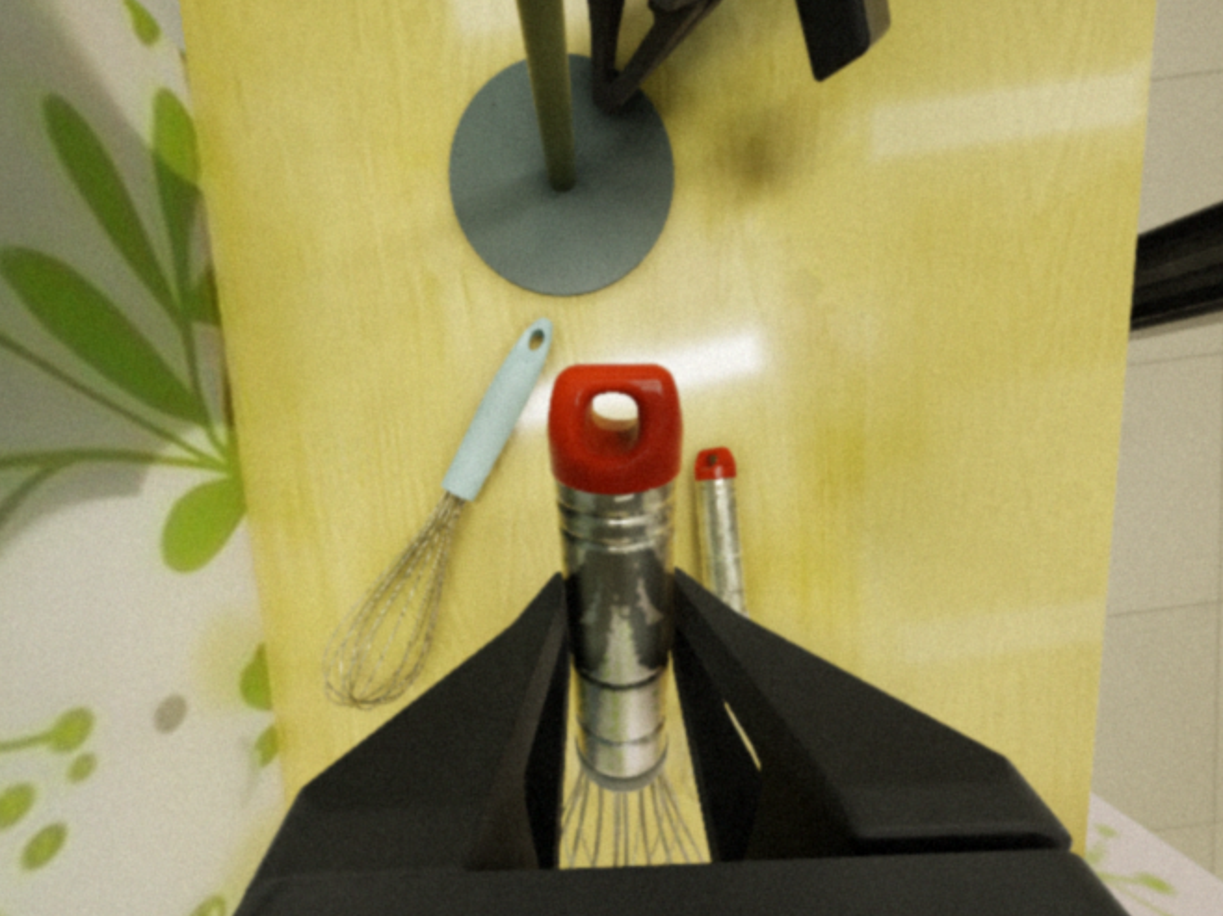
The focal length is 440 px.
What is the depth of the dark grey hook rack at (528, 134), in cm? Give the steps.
True size ≈ 13.4 cm
Edge pixels: (468, 103), (674, 172)
Size in the image = sqrt((674 - 468)^2 + (172 - 103)^2) = 217 px
Depth = focal length * true size / size in the image = 440 * 13.4 / 217 = 27.2 cm
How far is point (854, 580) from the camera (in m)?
0.312
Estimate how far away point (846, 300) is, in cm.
29.1
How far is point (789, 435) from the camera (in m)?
0.301
